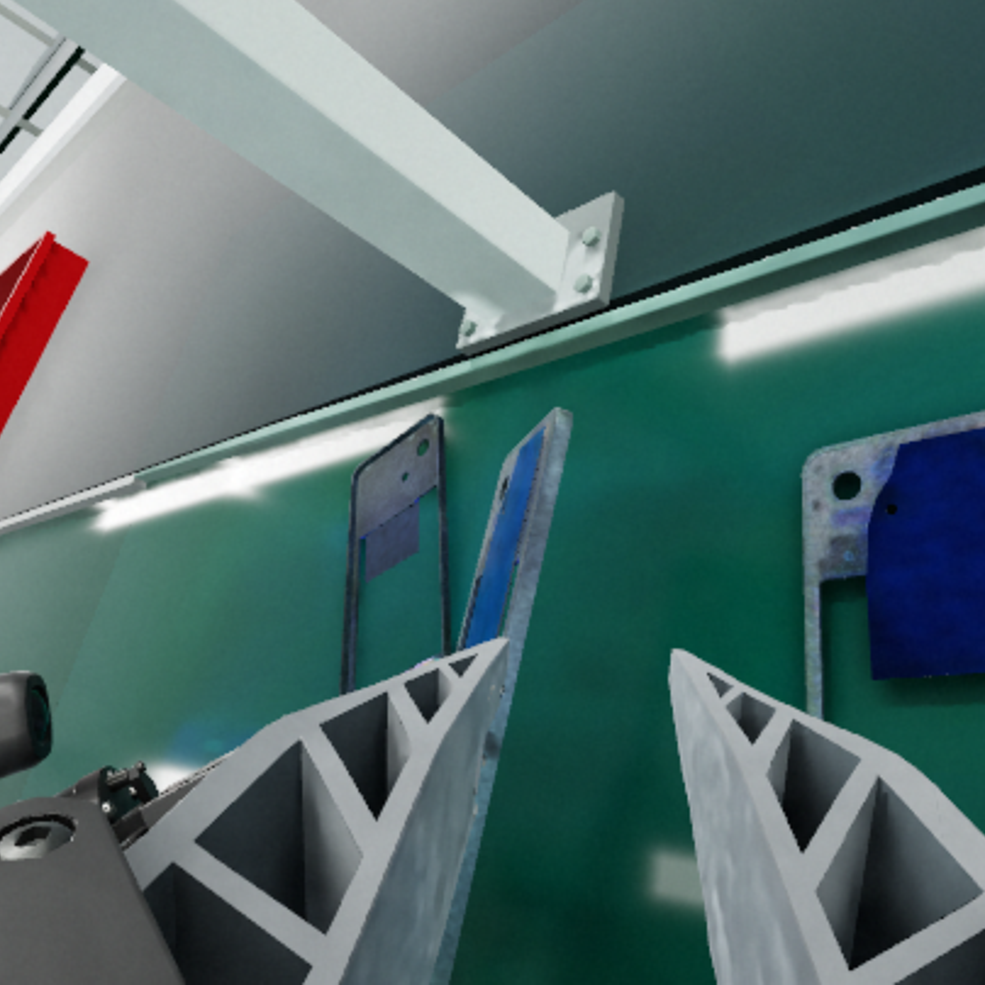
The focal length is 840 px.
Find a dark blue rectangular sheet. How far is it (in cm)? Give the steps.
Pixel: (966, 547)
Endpoints: (937, 436), (953, 674)
Span in the image = sqrt((953 - 937)**2 + (674 - 436)**2) = 239 px
Real span ~ 7.4 cm
Distance = focal length * real span / span in the image = 840 * 7.4 / 239 = 26.0 cm
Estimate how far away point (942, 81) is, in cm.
32.4
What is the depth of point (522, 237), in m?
0.41
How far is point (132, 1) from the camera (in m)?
0.29
